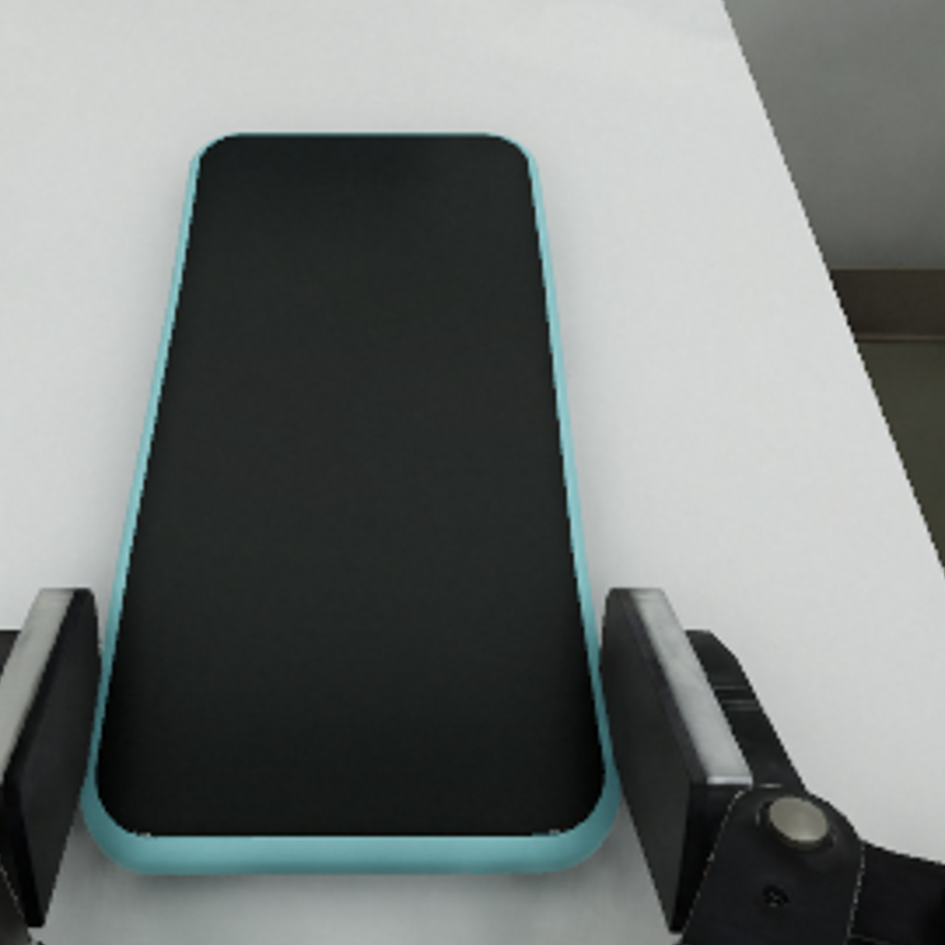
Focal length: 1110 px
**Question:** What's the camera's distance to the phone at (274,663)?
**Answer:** 152mm

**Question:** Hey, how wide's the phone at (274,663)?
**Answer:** 69mm

